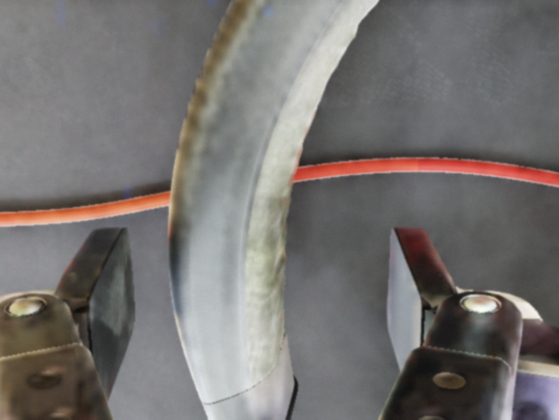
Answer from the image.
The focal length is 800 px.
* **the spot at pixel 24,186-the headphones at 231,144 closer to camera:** the headphones at 231,144
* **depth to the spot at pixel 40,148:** 0.197 meters
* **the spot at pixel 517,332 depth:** 0.109 meters
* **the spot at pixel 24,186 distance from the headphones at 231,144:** 0.081 meters
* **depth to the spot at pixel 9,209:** 0.201 meters
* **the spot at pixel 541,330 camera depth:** 0.120 meters
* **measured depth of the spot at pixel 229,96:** 0.137 meters
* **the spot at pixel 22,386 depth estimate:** 0.086 meters
